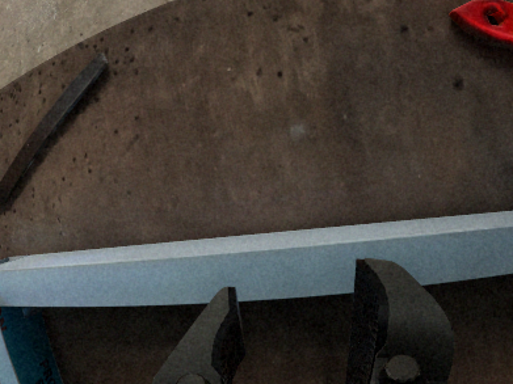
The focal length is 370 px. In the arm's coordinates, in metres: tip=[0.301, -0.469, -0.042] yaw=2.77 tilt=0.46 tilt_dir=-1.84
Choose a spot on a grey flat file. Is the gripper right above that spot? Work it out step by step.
Grey flat file: pixel (28, 152)
Spot straight below the gripper: (301, 263)
Offset right in the image ≈ -0.204 m
Offset up in the image ≈ 0.074 m
Image right, in the arm's axes = (cos(yaw), sin(yaw)) = (cos(2.77), sin(2.77)) = (-0.932, 0.363)
Image up, in the arm's axes = (-sin(yaw), cos(yaw)) = (-0.363, -0.932)
Move = offset right × image right + offset up × image up = -0.204 × (-0.932, 0.363) + 0.074 × (-0.363, -0.932) = (0.163, -0.143) m
New position = tip + move = (0.301, -0.469) + (0.163, -0.143) = (0.464, -0.612) m
Distance to move = √(0.163² + (-0.143)²) = 0.217 m
Lined up (within 0.02 m)? 0.217 ≥ 0.02, so no
